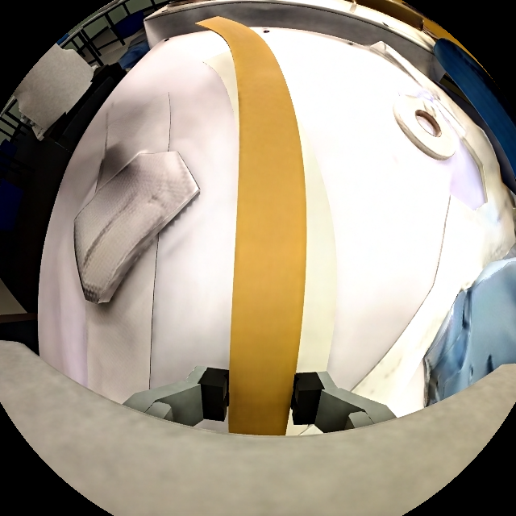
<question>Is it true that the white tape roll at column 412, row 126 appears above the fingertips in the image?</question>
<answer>Yes.</answer>
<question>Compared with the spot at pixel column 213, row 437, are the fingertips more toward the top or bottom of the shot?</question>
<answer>The fingertips are nearer the top of the shot than the spot at pixel column 213, row 437.</answer>
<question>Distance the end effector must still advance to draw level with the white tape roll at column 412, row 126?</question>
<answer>Still 54 millimetres.</answer>
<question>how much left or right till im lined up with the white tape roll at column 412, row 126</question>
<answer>Close to 159 millimetres right.</answer>
